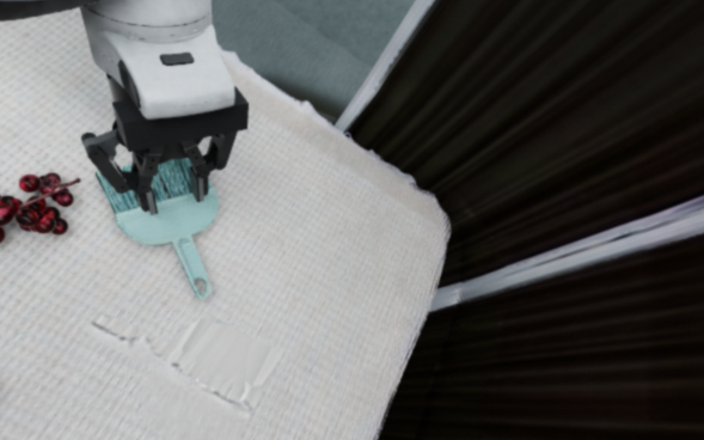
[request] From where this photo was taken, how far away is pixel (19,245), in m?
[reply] 0.43
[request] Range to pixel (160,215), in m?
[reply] 0.49
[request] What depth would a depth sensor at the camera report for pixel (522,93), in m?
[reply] 0.57
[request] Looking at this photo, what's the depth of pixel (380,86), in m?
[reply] 0.71
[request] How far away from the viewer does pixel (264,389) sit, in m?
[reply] 0.47
